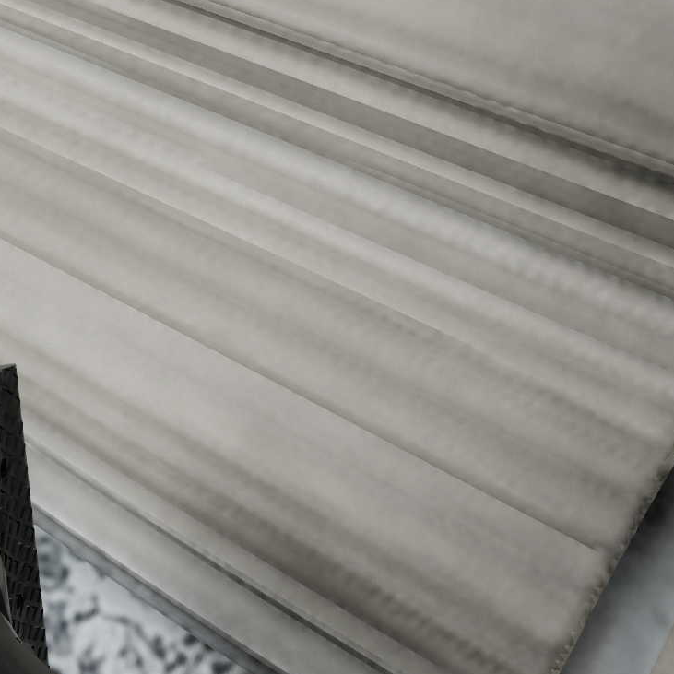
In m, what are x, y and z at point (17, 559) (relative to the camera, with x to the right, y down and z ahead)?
(-0.040, 0.028, 0.103)

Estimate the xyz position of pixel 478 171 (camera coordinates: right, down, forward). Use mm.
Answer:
(21, -25, 125)

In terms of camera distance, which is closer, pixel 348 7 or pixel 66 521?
pixel 348 7

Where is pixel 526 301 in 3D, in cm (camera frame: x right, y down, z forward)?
(2.8, -0.5, 12.3)

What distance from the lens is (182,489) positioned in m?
0.16

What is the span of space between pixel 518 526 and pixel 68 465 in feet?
0.29

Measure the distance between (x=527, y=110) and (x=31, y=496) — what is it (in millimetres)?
119

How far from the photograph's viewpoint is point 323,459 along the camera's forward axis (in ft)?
0.47

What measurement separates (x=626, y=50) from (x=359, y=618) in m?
0.10

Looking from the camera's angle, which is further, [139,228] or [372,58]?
[139,228]

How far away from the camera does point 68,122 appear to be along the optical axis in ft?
0.50

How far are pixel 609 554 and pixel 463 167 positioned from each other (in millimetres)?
63

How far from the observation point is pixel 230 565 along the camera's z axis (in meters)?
0.15

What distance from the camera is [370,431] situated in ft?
0.46

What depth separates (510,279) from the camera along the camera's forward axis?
123 mm

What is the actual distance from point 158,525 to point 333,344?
0.170ft

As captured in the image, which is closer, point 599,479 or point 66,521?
point 599,479

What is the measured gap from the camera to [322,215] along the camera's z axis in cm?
13.5

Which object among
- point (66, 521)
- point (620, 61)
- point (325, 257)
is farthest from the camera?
point (66, 521)

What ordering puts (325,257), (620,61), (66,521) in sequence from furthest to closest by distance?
(66,521) → (325,257) → (620,61)

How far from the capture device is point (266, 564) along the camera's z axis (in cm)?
15.4

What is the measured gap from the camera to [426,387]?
5.29 inches

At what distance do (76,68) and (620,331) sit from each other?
0.11m
